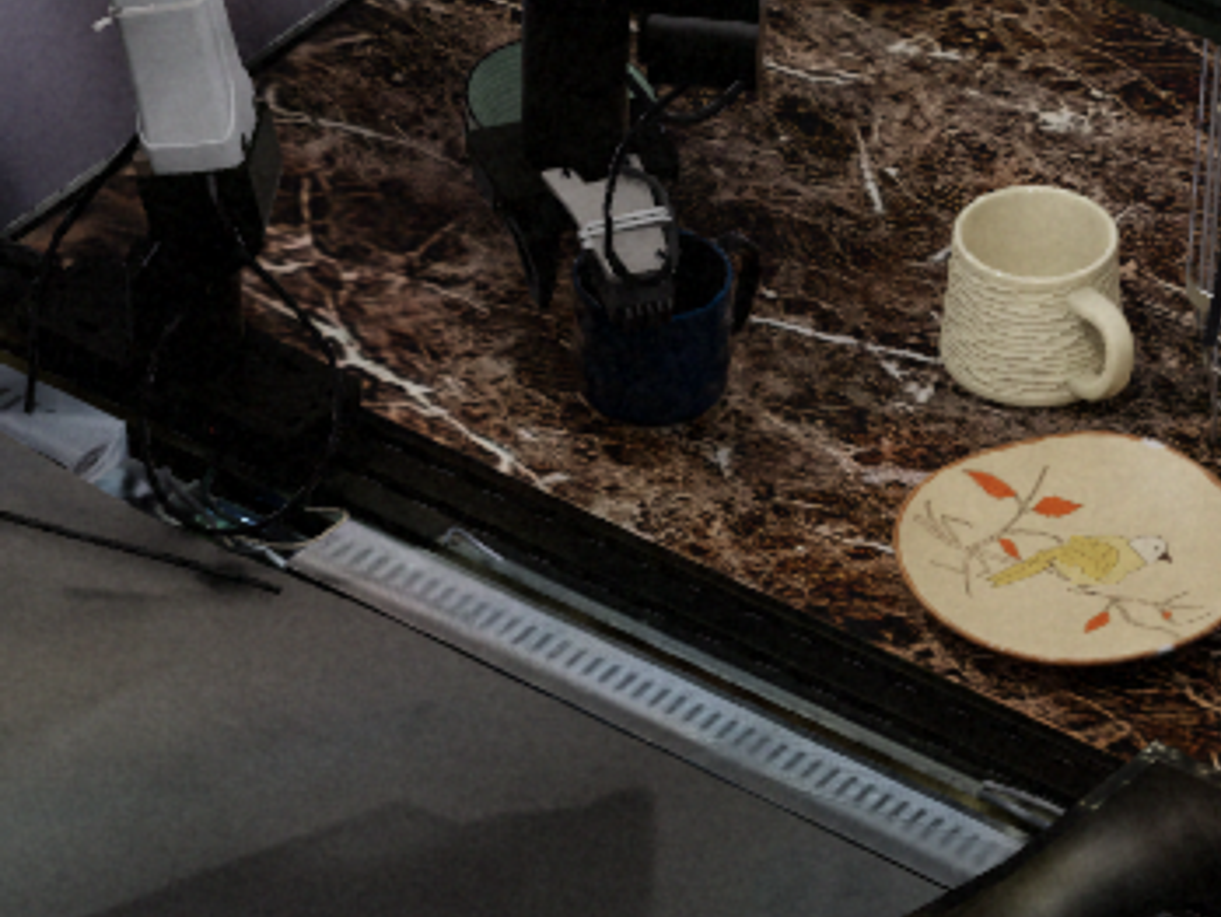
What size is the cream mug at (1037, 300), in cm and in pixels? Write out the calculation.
Physical size: about 12.6 cm
Opposite edges: (1037, 185), (1037, 406)
Apparent size = 406 - 185 = 221 px
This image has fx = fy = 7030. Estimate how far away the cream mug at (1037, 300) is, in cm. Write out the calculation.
Depth = focal length * physical size / apparent size = 7030 * 12.6 / 221 = 400.8 cm
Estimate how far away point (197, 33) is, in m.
3.699
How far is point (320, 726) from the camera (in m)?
3.646
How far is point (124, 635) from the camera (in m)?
3.697
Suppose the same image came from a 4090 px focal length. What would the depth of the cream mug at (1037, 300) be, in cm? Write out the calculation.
Depth = focal length * physical size / apparent size = 4090 * 12.6 / 221 = 233.2 cm
